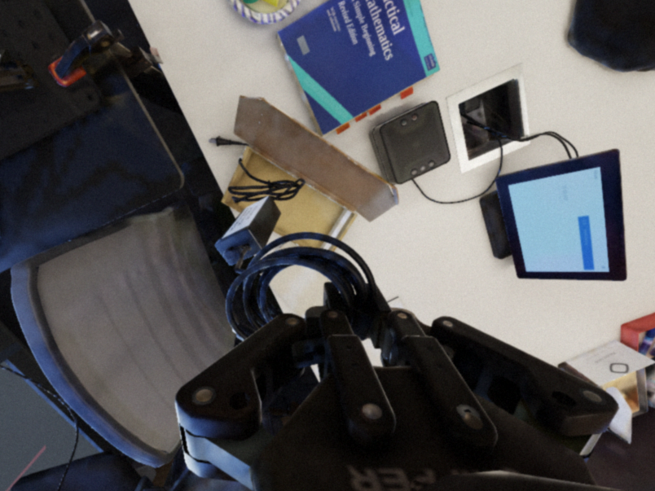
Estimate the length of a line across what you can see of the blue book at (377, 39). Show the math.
True span ≈ 25.1 cm
Edges: (296, 84), (424, 14)
Span in the image = sqrt((424 - 296)^2 + (84 - 14)^2) = 146 px
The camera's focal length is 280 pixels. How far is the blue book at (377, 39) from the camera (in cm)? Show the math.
Depth = focal length * true span / span in the image = 280 * 25.1 / 146 = 48.1 cm
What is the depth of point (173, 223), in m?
0.75
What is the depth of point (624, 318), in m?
0.82
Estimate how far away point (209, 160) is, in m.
0.59
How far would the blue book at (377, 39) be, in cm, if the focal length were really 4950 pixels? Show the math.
Depth = focal length * true span / span in the image = 4950 * 25.1 / 146 = 851.0 cm
